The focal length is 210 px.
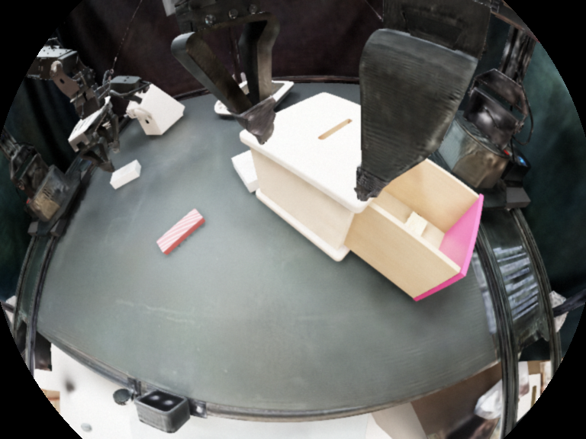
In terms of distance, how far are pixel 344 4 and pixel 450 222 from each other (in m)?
0.608

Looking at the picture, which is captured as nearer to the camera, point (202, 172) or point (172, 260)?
point (172, 260)

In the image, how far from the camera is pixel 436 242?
0.745ft

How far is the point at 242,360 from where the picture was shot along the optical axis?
0.180 meters

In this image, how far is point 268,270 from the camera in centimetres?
23.7

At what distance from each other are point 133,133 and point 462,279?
827 millimetres

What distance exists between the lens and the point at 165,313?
0.206 meters

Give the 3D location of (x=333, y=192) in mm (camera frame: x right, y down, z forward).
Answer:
(30, -21, 156)

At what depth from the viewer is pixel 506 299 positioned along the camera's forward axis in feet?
0.547

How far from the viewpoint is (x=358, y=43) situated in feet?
1.456

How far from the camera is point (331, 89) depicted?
51.3 cm

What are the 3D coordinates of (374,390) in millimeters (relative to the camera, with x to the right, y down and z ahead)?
(84, 178, 155)

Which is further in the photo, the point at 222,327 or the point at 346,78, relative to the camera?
the point at 346,78

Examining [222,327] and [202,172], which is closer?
[222,327]

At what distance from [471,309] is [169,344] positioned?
38.1cm

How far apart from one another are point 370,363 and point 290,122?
27.2 centimetres

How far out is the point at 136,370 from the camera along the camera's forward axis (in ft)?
0.522
